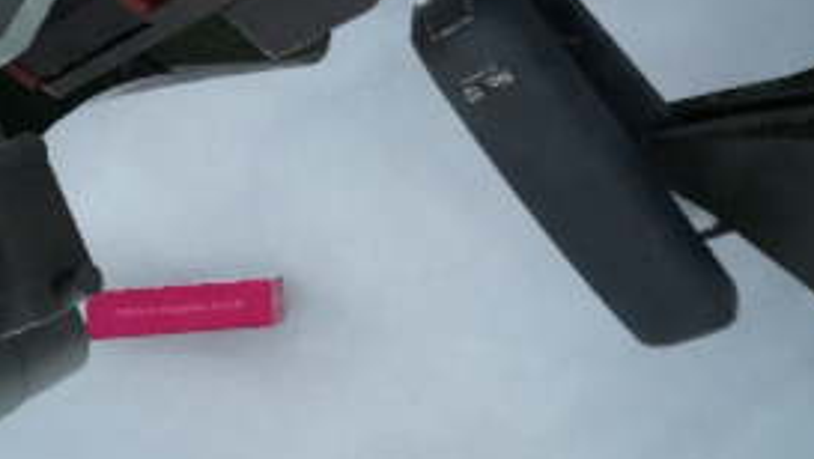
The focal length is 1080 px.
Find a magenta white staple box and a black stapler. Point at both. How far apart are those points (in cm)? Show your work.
Magenta white staple box: pixel (213, 314), depth ≈ 38.1 cm
Black stapler: pixel (532, 28), depth ≈ 27.8 cm
Difference in the image plane ≈ 13.6 cm
Depth difference = 38.1 - 27.8 = 10.3 cm
Straight-line distance = √(difference in the image plane² + depth difference²) = √(13.6² + 10.3²) = 17.1 cm
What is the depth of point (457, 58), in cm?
28.4
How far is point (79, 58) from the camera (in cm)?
16.5
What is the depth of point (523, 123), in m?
0.284
